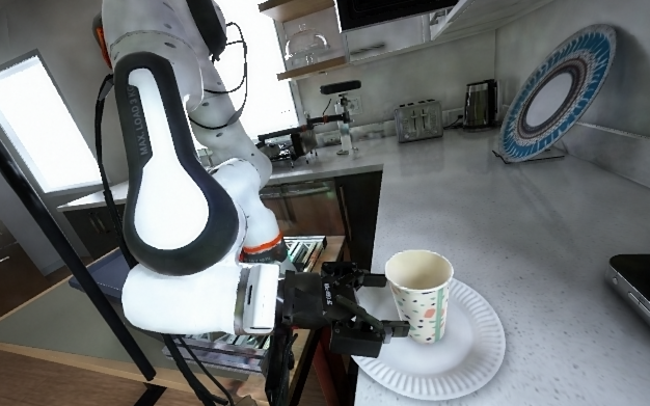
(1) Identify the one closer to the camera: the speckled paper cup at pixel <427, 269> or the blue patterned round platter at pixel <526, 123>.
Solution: The speckled paper cup.
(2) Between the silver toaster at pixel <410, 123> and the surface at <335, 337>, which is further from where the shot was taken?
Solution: The silver toaster at pixel <410, 123>.
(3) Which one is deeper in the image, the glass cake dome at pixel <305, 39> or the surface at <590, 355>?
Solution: The glass cake dome at pixel <305, 39>.
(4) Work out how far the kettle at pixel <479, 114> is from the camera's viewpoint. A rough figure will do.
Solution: Roughly 134 cm.
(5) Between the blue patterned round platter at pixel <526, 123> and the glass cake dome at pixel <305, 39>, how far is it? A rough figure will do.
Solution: Roughly 114 cm.
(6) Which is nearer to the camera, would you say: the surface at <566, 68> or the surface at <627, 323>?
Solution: The surface at <627, 323>.
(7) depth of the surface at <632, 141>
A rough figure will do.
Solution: Roughly 63 cm.
